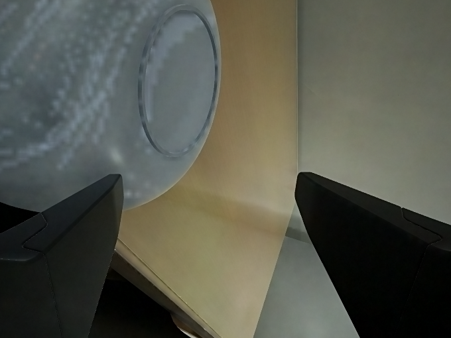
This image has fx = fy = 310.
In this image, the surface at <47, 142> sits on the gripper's left.
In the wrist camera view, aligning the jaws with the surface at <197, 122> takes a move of 0.0 centimeters left and 0.2 centimeters up.
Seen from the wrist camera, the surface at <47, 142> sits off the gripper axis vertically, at 1.3 centimeters up.
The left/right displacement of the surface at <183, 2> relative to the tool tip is 0.8 centimeters left.
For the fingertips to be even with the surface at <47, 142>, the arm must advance 1.2 centimeters.
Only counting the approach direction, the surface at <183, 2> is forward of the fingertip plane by 5.9 centimeters.
